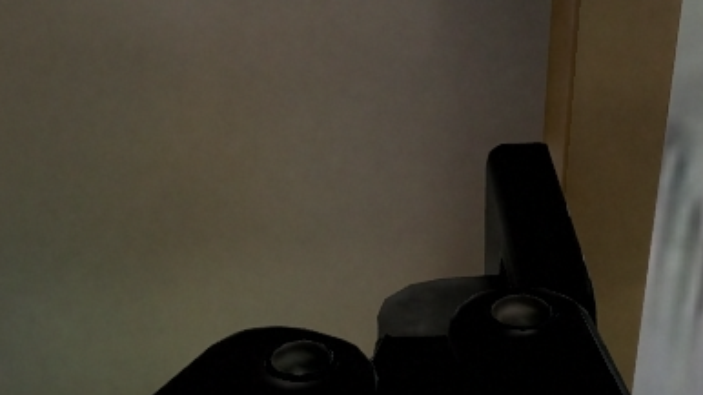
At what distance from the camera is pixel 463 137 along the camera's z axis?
0.187 metres

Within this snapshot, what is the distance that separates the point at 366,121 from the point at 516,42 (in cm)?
2.0

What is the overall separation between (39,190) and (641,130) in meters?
0.073

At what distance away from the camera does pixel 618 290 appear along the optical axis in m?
0.181

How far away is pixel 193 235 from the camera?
0.196m

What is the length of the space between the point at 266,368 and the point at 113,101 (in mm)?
72

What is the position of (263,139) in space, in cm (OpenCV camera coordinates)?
(-1.1, -0.7, 18.7)

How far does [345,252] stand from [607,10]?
0.182 ft

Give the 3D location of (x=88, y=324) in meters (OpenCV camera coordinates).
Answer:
(-0.035, 0.017, 0.205)

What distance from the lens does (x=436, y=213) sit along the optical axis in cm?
19.5

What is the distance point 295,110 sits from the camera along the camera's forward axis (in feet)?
0.604

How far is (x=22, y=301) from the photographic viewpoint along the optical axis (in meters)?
0.202

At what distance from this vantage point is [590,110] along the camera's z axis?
165mm

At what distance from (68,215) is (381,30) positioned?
47mm

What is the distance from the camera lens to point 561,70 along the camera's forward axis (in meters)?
0.169

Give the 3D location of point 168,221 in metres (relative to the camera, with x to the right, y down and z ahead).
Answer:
(-0.023, 0.003, 0.194)

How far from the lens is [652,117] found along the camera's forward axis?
16.6 centimetres
